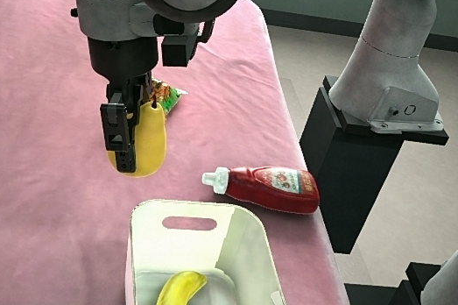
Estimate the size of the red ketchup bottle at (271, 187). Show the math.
Physical size ~ 13.7 cm
Opposite edges: (227, 181), (318, 194)
Apparent size = sqrt((318 - 227)**2 + (194 - 181)**2) = 92 px
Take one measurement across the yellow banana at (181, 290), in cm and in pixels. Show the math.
Physical size ~ 3.3 cm
Opposite edges: (169, 279), (189, 298)
Apparent size = sqrt((189 - 169)**2 + (298 - 279)**2) = 28 px
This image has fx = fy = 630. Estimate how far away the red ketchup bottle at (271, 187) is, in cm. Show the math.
Depth = focal length * physical size / apparent size = 630 * 13.7 / 92 = 93.8 cm
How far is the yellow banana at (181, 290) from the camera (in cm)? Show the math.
Depth = focal length * physical size / apparent size = 630 * 3.3 / 28 = 74.2 cm
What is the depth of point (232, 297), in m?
0.795
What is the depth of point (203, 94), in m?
1.189
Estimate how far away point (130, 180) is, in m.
0.948
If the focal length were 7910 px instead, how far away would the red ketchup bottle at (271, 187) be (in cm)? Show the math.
Depth = focal length * physical size / apparent size = 7910 * 13.7 / 92 = 1177.9 cm
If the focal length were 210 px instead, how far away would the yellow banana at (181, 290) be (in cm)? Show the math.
Depth = focal length * physical size / apparent size = 210 * 3.3 / 28 = 24.8 cm
